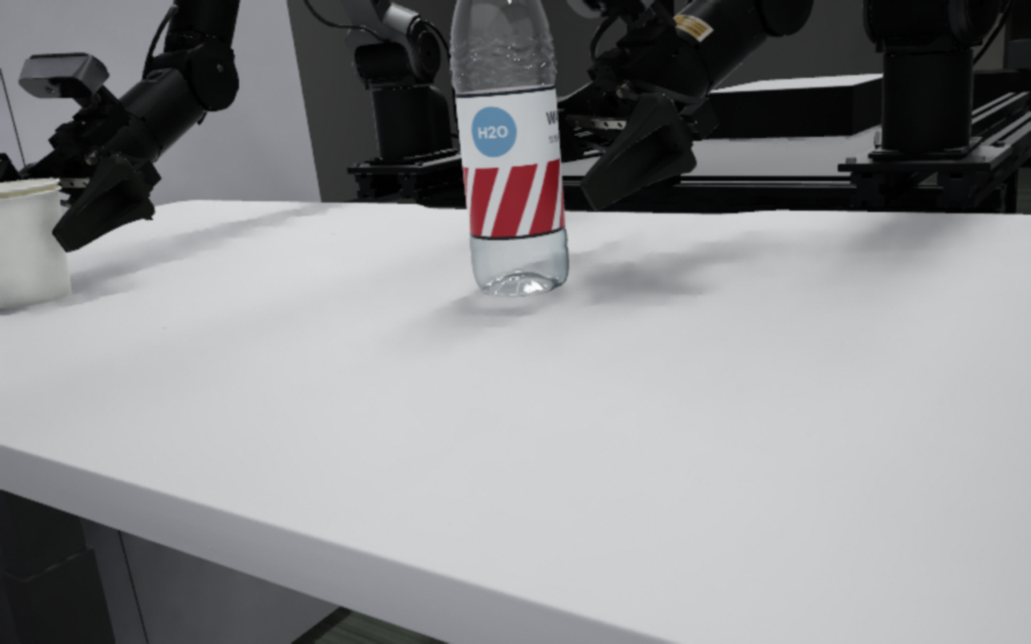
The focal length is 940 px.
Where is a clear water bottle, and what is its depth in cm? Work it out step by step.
Pixel: (500, 44)
Opposite edges: (460, 150), (559, 143)
Apparent size = √((559 − 460)² + (150 − 143)²) = 99 px
Actual size ≈ 6.2 cm
Distance from the camera = focal length × actual size ÷ apparent size = 940 × 6.2 ÷ 99 = 58.9 cm
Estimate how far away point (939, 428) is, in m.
0.35
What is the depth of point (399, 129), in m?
1.13
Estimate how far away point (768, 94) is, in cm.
135.8
